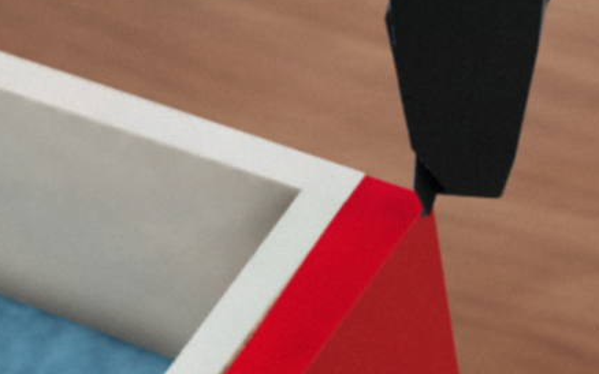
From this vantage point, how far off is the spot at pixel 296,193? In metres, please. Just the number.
0.559
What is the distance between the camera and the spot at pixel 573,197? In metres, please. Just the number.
0.672
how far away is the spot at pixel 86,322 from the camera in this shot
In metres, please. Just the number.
0.602
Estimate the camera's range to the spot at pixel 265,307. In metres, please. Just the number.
0.546
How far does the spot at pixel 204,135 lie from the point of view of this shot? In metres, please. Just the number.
0.567
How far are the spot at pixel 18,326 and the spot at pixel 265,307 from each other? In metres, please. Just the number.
0.062
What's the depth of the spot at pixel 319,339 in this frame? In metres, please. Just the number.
0.542
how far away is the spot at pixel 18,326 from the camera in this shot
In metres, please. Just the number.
0.599
